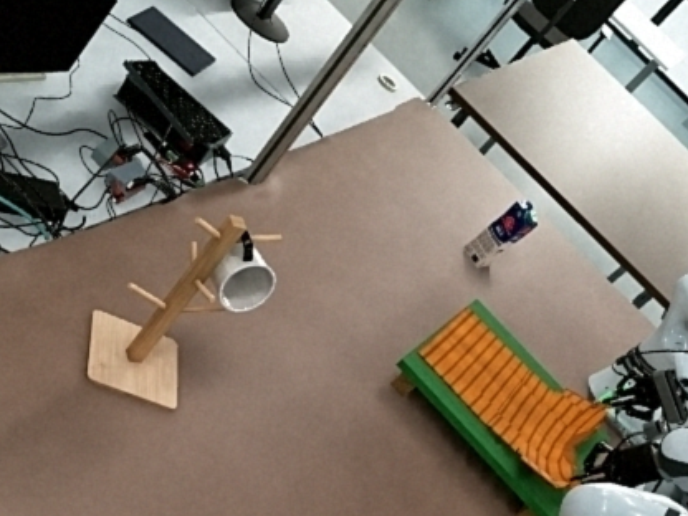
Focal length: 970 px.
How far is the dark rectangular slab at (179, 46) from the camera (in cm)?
238.0
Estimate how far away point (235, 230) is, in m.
1.443
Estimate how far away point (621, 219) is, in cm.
360.1
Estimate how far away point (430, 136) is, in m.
3.036
